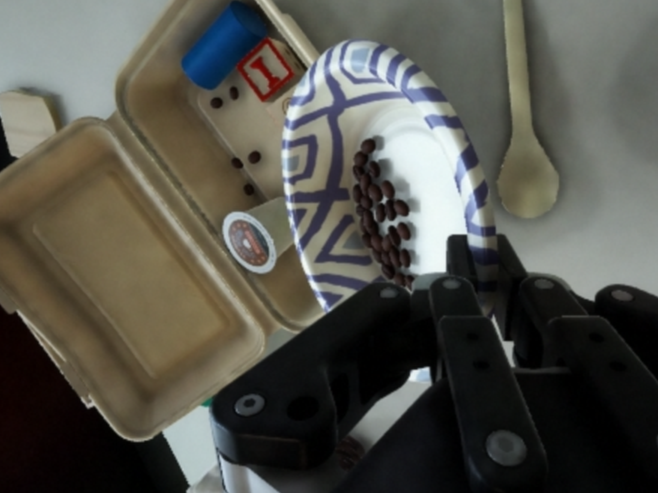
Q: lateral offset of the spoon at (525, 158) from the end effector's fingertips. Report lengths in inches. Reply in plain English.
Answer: Approximately 2.2 in right.
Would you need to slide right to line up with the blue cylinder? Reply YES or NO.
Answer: NO
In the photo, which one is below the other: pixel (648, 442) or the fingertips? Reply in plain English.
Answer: In the photo, pixel (648, 442) is below the fingertips.
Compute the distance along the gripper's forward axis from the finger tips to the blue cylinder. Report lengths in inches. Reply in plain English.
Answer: Around 6.6 in to go.
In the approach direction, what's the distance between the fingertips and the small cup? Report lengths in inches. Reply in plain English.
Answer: Looks like 5.3 in.
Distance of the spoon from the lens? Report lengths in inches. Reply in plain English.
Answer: The spoon sits about 11.4 in away.
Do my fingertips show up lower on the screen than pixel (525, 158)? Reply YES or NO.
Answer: YES.
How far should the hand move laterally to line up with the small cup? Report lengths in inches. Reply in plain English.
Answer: Around 4.7 in left.
